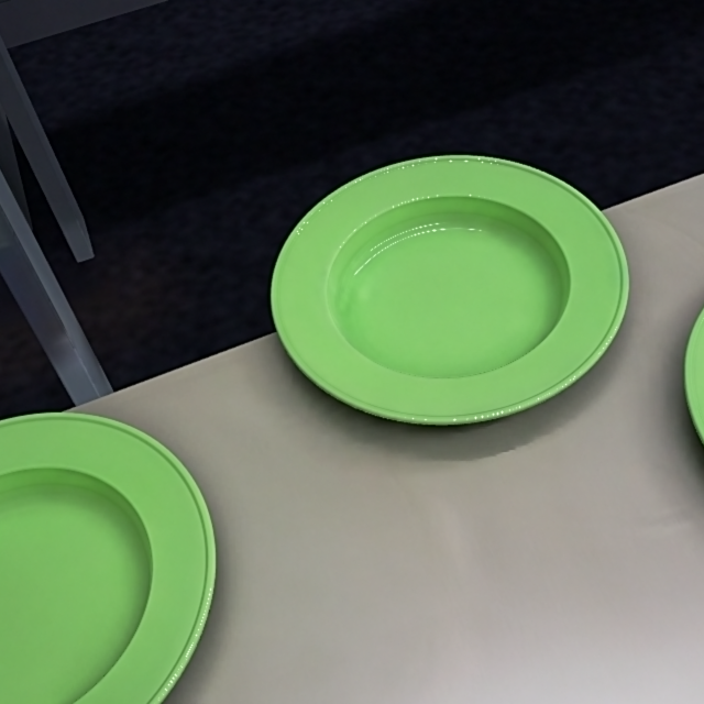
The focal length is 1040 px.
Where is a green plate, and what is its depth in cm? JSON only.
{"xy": [420, 250], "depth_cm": 40.0}
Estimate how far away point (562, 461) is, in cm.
34.0
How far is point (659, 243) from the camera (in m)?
0.393
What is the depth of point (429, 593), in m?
0.316
